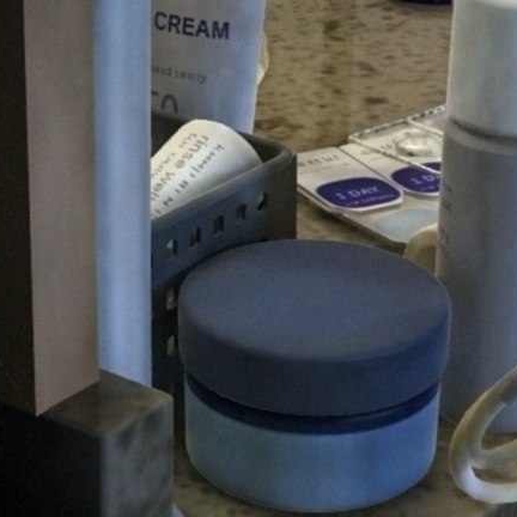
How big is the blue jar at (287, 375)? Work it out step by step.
True size: about 6.4 cm
Opposite edges: (184, 375), (441, 375)
Size in the image = 441 - 184 = 257 px
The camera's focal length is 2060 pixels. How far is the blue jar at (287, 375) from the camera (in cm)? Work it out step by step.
Depth = focal length * true size / size in the image = 2060 * 6.4 / 257 = 51.3 cm
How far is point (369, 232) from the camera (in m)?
0.663
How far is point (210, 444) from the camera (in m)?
0.515
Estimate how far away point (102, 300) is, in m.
0.449
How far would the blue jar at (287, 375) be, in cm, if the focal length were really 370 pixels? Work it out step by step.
Depth = focal length * true size / size in the image = 370 * 6.4 / 257 = 9.2 cm
